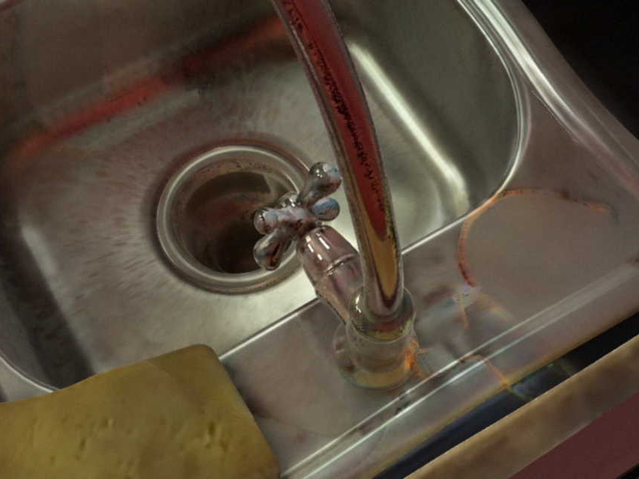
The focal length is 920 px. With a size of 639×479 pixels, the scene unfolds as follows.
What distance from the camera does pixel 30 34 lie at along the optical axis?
1.899ft

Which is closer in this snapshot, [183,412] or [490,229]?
[183,412]

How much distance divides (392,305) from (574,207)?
0.15m

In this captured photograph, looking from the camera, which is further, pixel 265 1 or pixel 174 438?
pixel 265 1

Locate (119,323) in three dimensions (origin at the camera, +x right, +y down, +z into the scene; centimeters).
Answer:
(-13.0, 5.5, 59.3)

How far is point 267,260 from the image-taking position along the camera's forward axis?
0.46 meters

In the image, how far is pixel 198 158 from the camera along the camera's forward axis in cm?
65.1

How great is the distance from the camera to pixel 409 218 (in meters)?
0.62

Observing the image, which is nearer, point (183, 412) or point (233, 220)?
point (183, 412)

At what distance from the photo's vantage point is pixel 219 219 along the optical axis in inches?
26.97

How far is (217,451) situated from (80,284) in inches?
9.22

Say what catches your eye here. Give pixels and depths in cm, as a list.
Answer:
- chrome tap spout (370, 185): 32.7 cm
- chrome tap handle (287, 223): 43.9 cm

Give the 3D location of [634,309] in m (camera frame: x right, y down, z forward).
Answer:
(0.156, 0.035, 0.458)

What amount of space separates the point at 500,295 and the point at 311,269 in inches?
4.08

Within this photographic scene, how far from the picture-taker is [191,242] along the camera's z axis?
668 mm

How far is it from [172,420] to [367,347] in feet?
0.31

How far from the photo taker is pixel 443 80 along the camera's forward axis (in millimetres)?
607

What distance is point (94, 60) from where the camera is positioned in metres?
0.63
